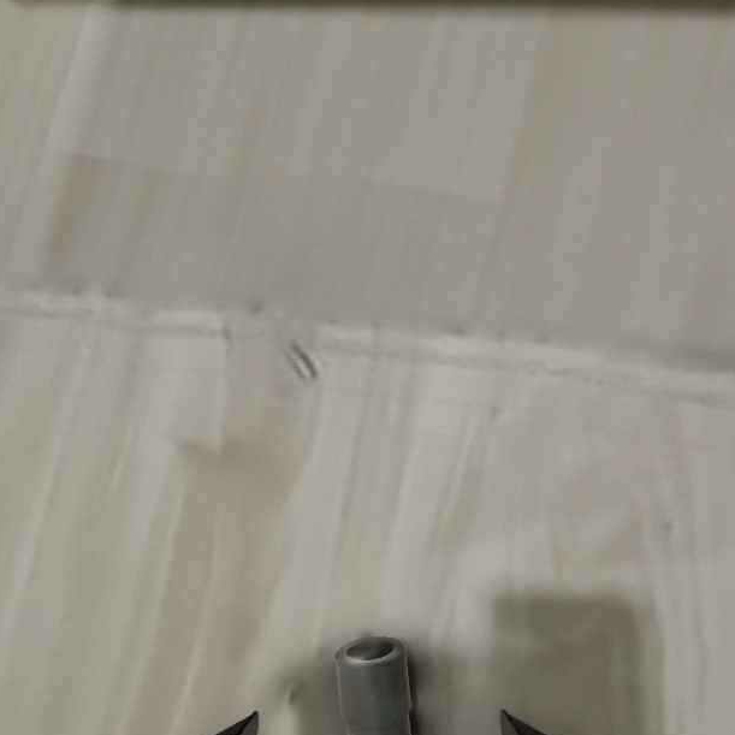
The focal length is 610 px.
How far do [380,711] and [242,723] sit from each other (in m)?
0.07

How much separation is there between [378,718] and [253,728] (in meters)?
0.07

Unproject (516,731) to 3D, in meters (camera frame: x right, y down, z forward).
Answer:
(0.031, 0.077, 0.128)

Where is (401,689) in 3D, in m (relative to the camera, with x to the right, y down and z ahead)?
(0.011, 0.104, 0.196)

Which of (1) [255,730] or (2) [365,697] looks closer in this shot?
(1) [255,730]

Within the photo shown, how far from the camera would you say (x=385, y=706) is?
192mm

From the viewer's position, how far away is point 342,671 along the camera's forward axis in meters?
0.20

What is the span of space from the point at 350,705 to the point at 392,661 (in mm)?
19

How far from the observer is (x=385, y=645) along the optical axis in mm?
210

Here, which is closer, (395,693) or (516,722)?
(516,722)

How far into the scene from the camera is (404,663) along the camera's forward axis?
0.655 ft

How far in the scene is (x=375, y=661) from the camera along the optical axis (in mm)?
195

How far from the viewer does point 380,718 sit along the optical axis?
0.19m

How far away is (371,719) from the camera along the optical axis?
0.19m

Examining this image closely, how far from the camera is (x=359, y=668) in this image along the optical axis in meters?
0.19

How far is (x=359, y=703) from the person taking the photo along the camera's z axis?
0.19 meters

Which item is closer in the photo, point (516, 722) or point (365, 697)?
point (516, 722)

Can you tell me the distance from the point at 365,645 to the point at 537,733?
0.10 meters

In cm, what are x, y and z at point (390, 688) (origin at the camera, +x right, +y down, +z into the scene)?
(0.7, 10.2, 19.3)
